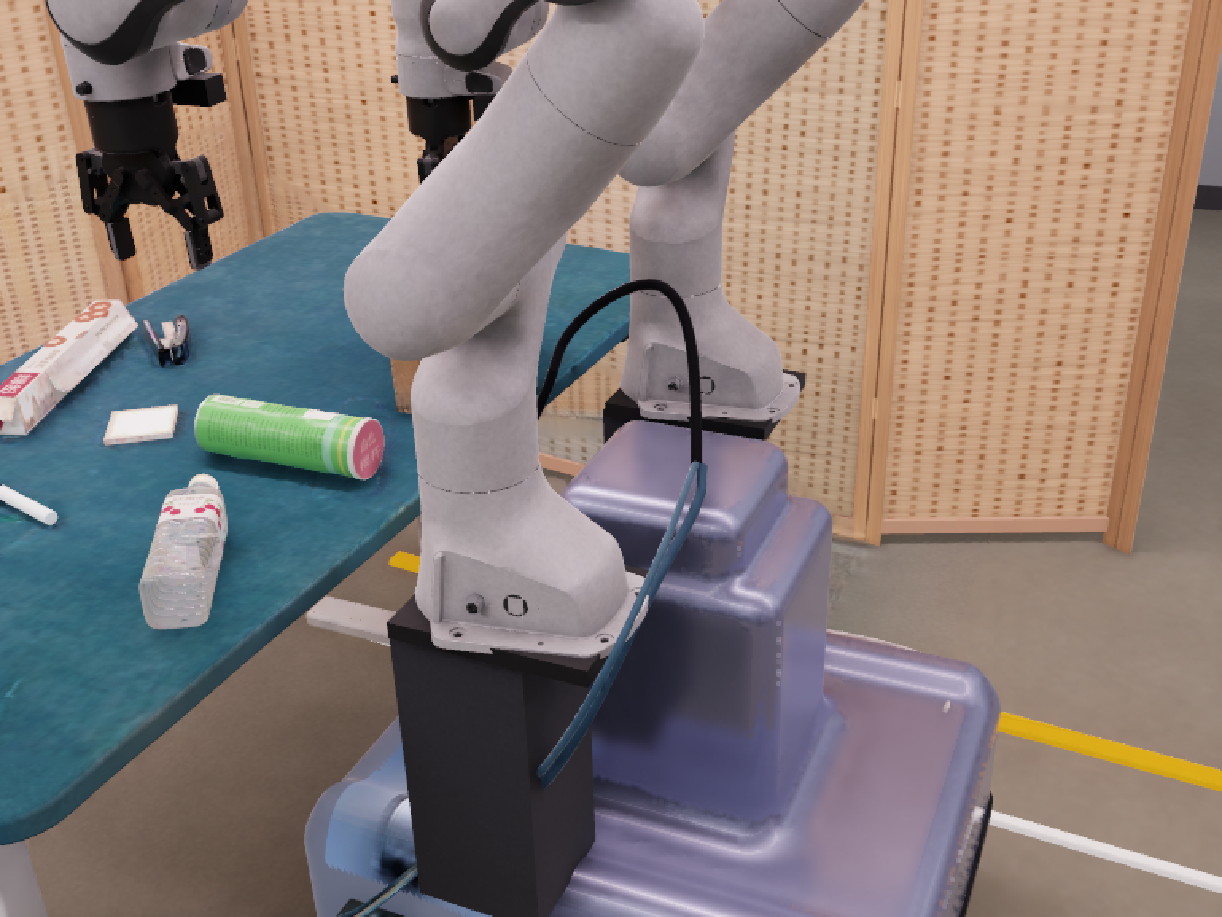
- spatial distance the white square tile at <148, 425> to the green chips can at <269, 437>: 21 centimeters
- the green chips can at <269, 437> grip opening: 7 centimeters
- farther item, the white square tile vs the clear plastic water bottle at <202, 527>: the white square tile
